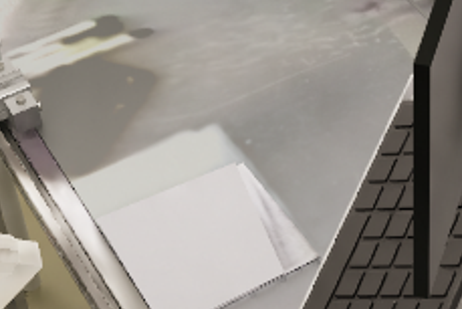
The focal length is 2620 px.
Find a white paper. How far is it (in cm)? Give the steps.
Position in the image: (204, 221)
Opposite edges: (131, 277), (275, 203)
Apparent size = √((275 − 131)² + (277 − 203)²) = 162 px
Actual size ≈ 15.7 cm
Depth = focal length × actual size ÷ apparent size = 2620 × 15.7 ÷ 162 = 253.9 cm
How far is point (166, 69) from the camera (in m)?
2.666
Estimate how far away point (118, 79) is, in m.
2.665
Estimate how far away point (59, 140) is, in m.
2.613
